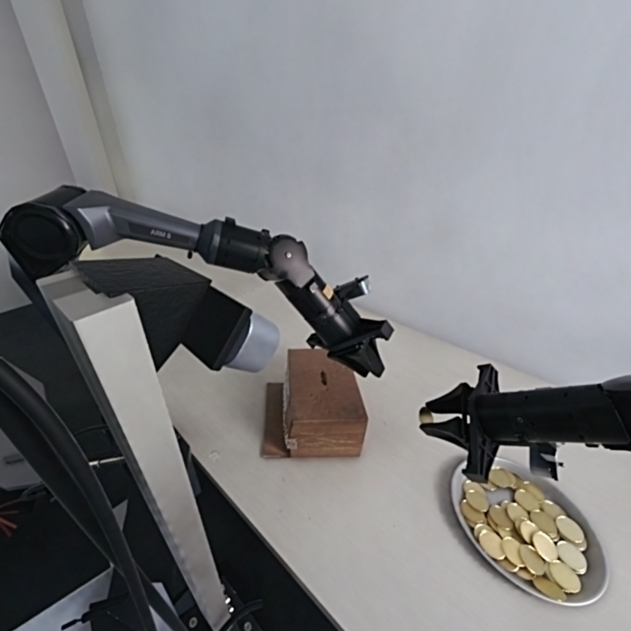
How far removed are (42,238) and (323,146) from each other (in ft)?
2.58

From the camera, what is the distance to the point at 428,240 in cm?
80.5

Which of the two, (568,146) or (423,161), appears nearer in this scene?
(568,146)

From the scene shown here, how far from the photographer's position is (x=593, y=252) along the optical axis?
637mm

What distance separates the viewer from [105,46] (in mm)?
1262

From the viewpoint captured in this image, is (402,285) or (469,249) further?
(402,285)

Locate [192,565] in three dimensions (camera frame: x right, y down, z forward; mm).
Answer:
(-82, 161, 177)

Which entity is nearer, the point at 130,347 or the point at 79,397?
the point at 130,347

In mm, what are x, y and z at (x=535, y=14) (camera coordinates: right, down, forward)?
(368, -517, 549)

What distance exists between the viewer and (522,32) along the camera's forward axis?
1.856 ft

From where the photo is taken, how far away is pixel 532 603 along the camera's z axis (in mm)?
413

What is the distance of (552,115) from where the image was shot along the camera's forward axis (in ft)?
1.93

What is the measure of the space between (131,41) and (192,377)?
1.46 m

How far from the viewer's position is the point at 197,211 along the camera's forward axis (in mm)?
1360

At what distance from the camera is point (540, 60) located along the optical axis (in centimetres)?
56.8

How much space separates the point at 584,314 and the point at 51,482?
2.911 feet

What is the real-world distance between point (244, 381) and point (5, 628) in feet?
3.59
